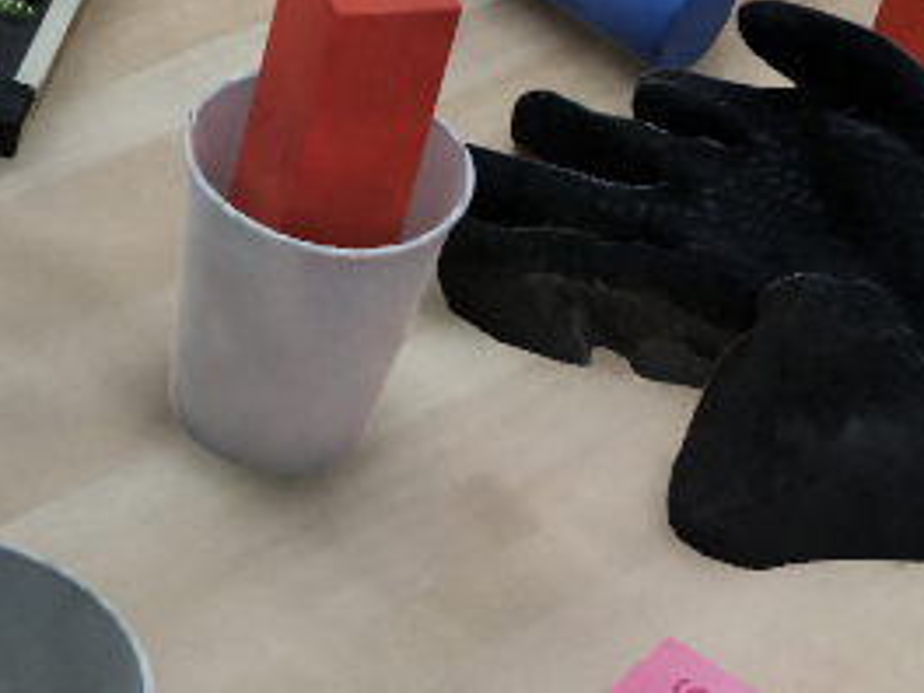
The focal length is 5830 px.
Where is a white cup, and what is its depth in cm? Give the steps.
Location: (285, 334)
Edge pixels: (182, 253), (416, 308)
Apparent span = sqrt((416 - 182)^2 + (308 - 253)^2) = 240 px
Physical span: about 6.4 cm
Depth = focal length * physical span / apparent span = 5830 * 6.4 / 240 = 155.5 cm
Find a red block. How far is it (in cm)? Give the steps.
Location: (358, 138)
Edge pixels: (262, 56), (436, 100)
Apparent span = sqrt((436 - 262)^2 + (100 - 56)^2) = 179 px
Physical span: about 5.0 cm
Depth = focal length * physical span / apparent span = 5830 * 5.0 / 179 = 162.8 cm
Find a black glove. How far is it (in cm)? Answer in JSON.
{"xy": [820, 264], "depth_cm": 166.8}
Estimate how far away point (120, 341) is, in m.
1.619
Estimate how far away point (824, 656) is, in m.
1.586
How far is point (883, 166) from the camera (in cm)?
168.3
